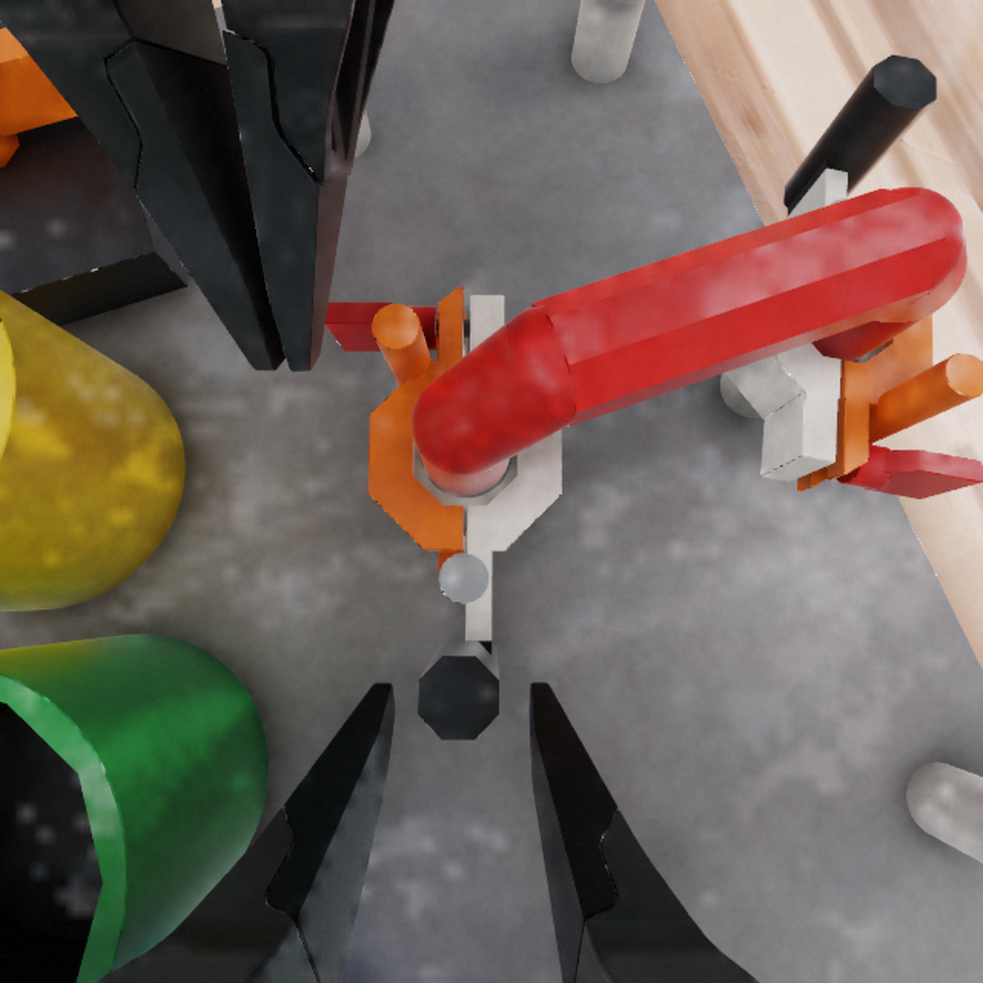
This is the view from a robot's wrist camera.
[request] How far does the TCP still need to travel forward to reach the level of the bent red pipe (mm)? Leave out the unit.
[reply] 14
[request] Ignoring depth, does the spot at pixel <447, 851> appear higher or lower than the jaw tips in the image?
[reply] Lower.
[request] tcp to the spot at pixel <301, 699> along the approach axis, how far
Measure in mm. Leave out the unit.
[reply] 36
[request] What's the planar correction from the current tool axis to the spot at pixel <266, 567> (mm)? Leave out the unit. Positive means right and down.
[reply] [-70, 13]
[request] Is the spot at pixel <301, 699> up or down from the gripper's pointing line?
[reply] down
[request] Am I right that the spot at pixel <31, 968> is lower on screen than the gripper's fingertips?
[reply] Yes.
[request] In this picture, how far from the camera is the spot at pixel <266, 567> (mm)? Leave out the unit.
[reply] 193
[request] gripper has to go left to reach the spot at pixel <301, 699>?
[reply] Yes.
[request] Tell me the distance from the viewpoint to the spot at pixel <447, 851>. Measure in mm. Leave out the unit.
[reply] 179
